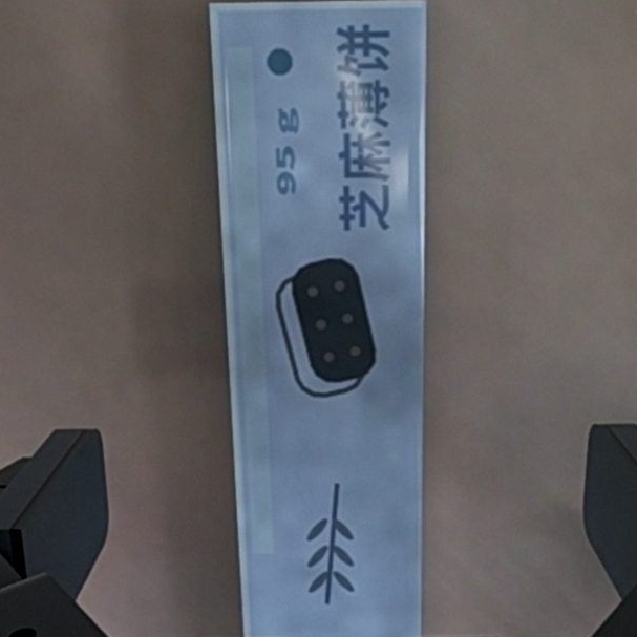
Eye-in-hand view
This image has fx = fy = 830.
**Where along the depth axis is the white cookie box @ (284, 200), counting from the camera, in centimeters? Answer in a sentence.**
The depth is 17.6 cm.

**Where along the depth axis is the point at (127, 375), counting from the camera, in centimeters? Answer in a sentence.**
The depth is 23.9 cm.

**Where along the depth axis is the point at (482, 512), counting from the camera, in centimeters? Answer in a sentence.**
The depth is 24.7 cm.

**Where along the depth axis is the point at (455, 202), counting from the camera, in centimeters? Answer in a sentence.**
The depth is 22.3 cm.

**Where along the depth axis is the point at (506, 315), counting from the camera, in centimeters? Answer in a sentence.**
The depth is 23.1 cm.

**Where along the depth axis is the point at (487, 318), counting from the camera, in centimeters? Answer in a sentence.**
The depth is 23.2 cm.

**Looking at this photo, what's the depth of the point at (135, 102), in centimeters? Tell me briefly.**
21.9 cm from the camera.

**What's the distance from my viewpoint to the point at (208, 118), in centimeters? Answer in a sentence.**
The point at (208, 118) sits about 21.9 cm away.

